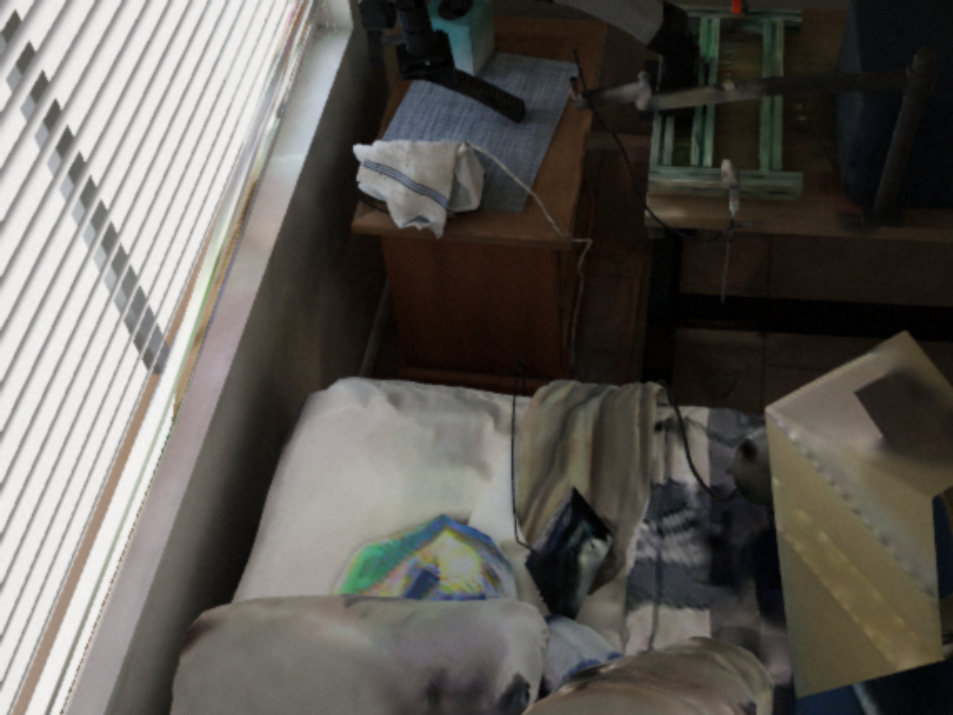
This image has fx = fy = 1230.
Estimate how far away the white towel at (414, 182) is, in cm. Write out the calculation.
Real size ≈ 17.8 cm
Endpoints: (358, 170), (451, 190)
Size in the image = √((451 - 358)² + (190 - 170)²) = 95 px
Distance = focal length × real size / size in the image = 1230 × 17.8 / 95 = 230.5 cm
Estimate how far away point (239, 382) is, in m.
2.071
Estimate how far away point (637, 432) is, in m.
2.033
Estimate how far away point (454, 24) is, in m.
2.481
